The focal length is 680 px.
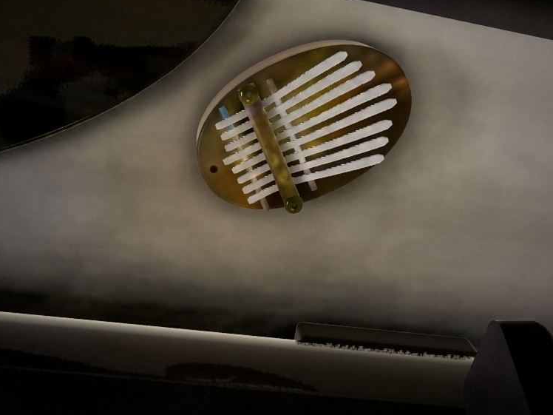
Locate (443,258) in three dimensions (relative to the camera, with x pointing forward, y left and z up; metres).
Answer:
(0.245, -0.059, -0.018)

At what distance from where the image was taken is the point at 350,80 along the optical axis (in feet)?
0.649

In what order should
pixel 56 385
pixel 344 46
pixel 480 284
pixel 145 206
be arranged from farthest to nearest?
pixel 480 284
pixel 145 206
pixel 344 46
pixel 56 385

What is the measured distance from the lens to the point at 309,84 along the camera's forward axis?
0.202 m

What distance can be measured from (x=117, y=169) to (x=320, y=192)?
6.7 centimetres

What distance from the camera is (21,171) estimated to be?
0.713 feet

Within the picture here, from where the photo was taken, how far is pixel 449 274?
0.247 m

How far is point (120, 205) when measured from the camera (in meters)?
0.225

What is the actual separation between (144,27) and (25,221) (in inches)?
3.01

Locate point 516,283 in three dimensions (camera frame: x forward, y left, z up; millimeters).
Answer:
(252, -86, -27)

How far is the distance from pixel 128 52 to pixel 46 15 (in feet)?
0.082

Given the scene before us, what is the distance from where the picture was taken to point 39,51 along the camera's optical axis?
197 mm

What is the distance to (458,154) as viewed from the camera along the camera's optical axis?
0.765 feet

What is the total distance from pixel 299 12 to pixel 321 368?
0.356ft

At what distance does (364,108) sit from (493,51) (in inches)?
2.00

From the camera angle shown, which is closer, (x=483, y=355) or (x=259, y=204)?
(x=483, y=355)

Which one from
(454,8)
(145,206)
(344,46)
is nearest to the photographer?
(454,8)

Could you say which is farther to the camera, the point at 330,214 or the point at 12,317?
the point at 330,214

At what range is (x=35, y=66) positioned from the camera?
19.8 centimetres

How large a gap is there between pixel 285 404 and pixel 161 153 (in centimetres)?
8.8

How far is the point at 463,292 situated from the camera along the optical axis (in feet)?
0.822

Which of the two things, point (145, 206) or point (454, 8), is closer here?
point (454, 8)

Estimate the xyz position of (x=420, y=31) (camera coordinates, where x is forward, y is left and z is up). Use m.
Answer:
(0.218, -0.045, 0.055)
